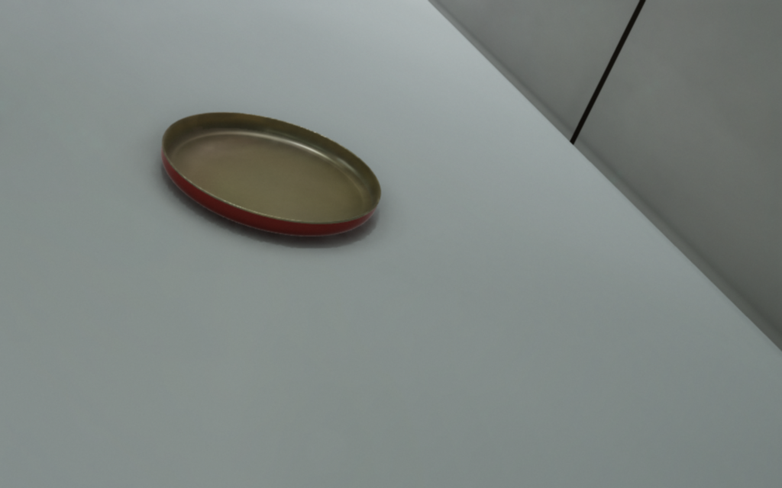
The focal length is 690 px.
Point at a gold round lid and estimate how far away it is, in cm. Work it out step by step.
Position in the image: (269, 194)
Opposite edges: (161, 147), (379, 202)
Size in the image = sqrt((379 - 161)**2 + (202 - 147)**2) = 225 px
Real size ~ 6.7 cm
Depth = focal length * real size / size in the image = 690 * 6.7 / 225 = 20.5 cm
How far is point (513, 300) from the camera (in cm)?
19.7
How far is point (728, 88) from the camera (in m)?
0.27
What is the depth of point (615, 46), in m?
0.34
